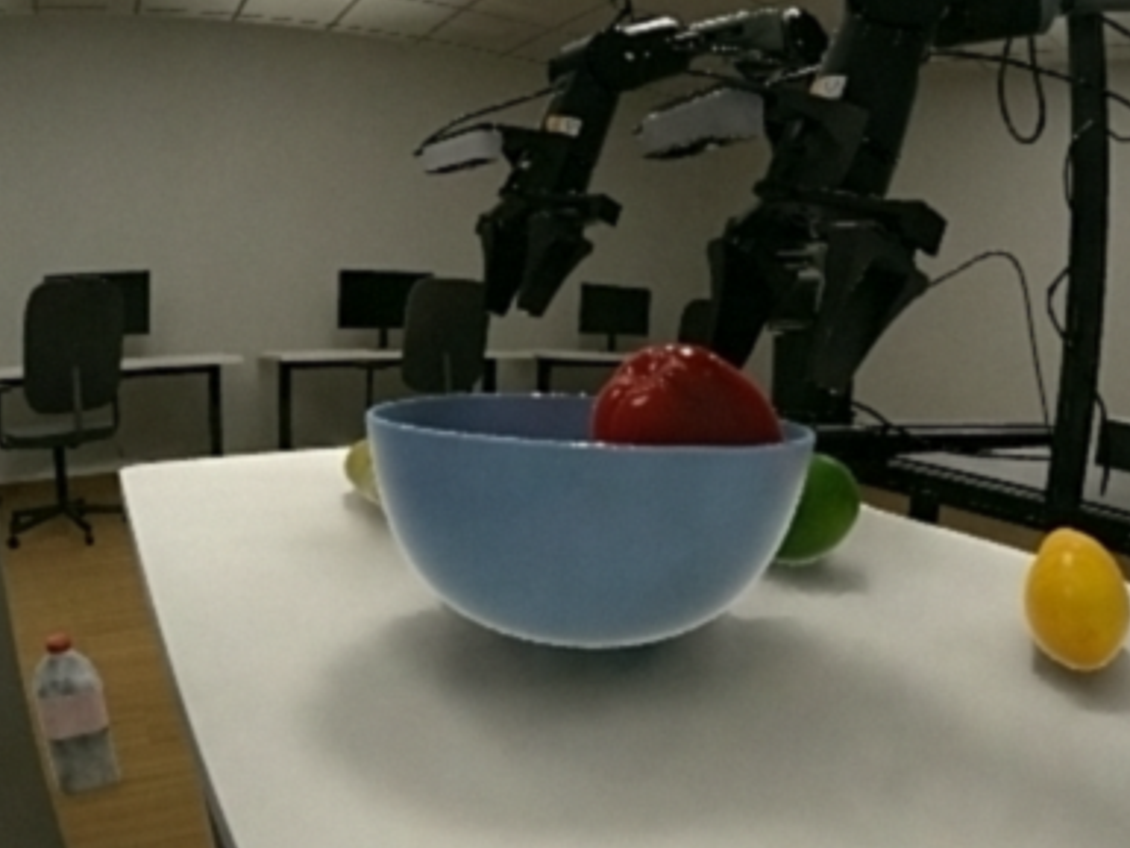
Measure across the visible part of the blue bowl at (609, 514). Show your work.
Real span ≈ 15.7 cm
Opposite edges: (382, 499), (777, 547)
Span in the image = √((777 − 382)² + (547 − 499)²) = 398 px
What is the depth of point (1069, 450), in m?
0.642
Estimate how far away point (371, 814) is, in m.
0.220
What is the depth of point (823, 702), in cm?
30.7
